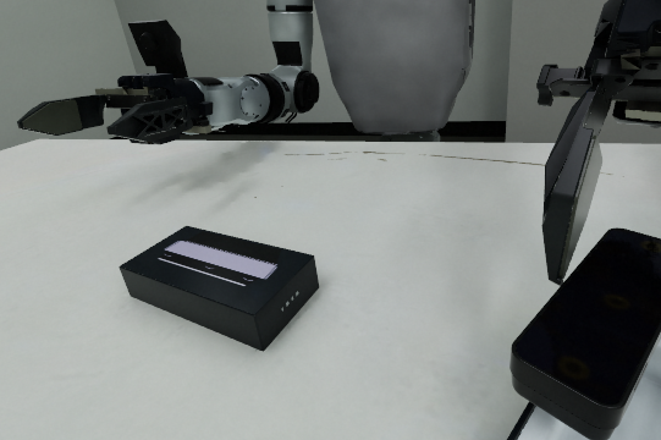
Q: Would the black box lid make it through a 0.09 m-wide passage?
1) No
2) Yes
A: 2)
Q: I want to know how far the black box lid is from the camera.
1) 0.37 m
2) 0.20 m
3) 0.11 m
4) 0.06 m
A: 2)
